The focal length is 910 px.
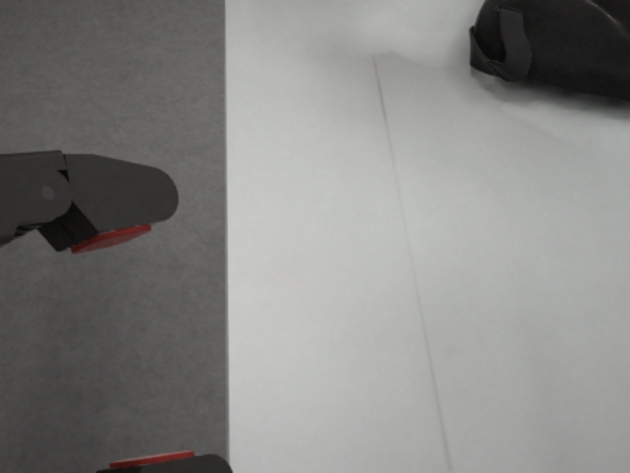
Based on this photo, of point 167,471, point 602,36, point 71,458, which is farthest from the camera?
point 71,458

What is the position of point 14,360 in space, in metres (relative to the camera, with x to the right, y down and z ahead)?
(-0.491, 0.202, 1.477)

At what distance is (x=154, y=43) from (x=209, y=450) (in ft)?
3.604

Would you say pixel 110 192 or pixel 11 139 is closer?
pixel 110 192

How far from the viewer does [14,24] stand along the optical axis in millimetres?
2127

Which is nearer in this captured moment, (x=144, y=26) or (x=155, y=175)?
(x=155, y=175)

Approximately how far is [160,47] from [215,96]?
22.1cm

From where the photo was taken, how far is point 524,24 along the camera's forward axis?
861 mm

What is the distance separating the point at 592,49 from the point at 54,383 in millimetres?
1003

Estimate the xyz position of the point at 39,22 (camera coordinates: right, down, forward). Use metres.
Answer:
(-0.651, -0.505, 2.143)

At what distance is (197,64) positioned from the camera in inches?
82.83

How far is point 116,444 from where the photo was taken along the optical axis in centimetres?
139.3

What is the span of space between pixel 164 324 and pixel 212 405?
18.5 centimetres

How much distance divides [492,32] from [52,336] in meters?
0.967

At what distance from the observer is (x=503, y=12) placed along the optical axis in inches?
33.38

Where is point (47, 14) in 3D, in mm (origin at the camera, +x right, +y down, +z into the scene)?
(-642, -533, 2172)

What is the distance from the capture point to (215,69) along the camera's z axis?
2.099 m

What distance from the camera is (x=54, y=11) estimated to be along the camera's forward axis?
2.183 meters

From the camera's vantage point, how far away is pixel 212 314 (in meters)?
1.593

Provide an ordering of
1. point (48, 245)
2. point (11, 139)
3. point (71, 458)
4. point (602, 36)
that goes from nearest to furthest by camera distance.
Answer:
point (602, 36), point (71, 458), point (48, 245), point (11, 139)

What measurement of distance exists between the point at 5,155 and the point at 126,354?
3.909ft

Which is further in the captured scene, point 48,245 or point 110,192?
point 48,245

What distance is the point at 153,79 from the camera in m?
2.044
